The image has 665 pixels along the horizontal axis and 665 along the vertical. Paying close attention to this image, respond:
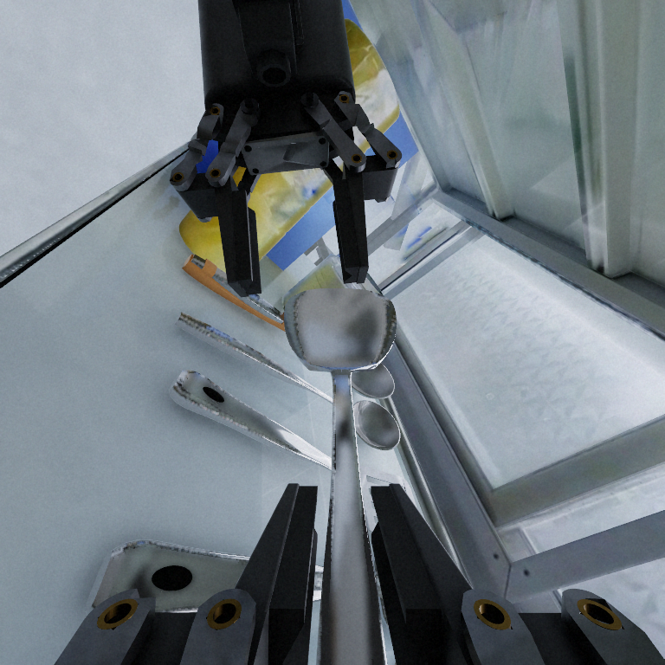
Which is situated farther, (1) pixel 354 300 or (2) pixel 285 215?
(2) pixel 285 215

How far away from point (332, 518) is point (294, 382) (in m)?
0.196

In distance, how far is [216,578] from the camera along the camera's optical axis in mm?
130

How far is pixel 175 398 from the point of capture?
7.02 inches

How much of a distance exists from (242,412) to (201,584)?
0.323 feet

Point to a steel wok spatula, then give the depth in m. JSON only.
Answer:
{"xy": [322, 319], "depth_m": 0.245}

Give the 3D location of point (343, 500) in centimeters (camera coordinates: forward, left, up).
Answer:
(10.5, -0.4, -6.4)

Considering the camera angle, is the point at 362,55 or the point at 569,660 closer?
the point at 569,660

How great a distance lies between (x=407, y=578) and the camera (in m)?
0.066

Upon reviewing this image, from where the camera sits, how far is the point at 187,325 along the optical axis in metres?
0.223

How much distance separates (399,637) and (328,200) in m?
0.505

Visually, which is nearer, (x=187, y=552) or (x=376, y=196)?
(x=187, y=552)

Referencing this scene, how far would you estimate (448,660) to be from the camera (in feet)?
0.180

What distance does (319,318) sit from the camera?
247mm

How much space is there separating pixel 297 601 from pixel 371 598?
36mm

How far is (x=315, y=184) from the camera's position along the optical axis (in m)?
0.306

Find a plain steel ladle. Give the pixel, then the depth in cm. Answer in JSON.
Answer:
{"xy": [188, 322], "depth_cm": 22.4}

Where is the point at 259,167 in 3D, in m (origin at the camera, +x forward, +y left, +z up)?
(0.176, 0.047, 0.105)

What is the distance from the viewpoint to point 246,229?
149mm
